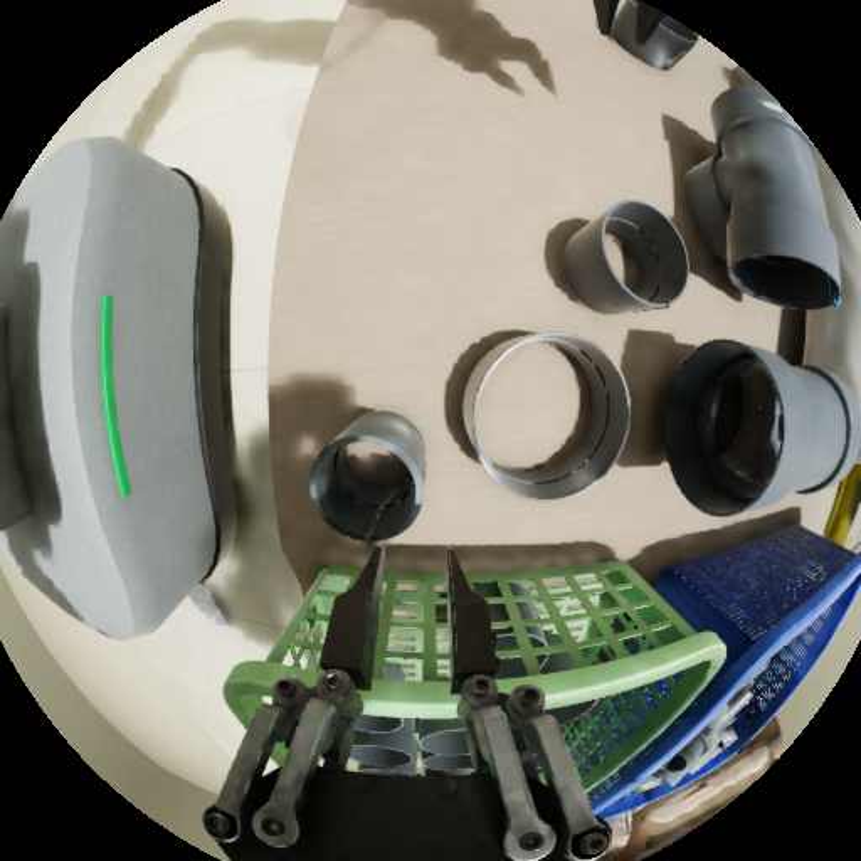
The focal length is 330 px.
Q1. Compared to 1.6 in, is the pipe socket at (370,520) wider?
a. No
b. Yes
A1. b. Yes

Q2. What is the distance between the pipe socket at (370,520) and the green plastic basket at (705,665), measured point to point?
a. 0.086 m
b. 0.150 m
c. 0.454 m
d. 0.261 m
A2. d. 0.261 m

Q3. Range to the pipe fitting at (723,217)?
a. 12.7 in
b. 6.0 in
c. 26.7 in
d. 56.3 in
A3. b. 6.0 in

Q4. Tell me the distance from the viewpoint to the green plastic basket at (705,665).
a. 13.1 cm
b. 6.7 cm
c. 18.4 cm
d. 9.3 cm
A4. a. 13.1 cm

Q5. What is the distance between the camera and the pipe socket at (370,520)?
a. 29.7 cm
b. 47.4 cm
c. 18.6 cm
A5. c. 18.6 cm

